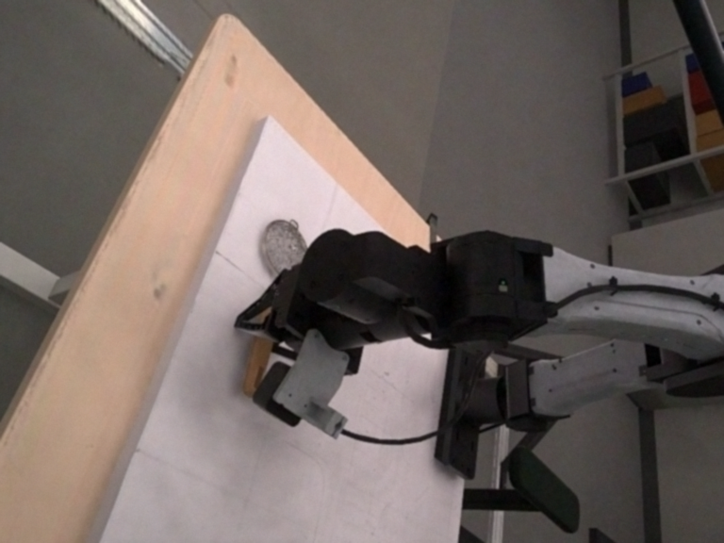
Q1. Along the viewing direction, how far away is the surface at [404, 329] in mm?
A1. 480

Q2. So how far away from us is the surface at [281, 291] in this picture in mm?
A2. 569

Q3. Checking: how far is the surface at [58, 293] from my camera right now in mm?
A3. 1085

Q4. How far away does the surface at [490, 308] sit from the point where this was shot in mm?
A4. 464

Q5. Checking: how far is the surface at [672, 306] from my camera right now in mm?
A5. 509

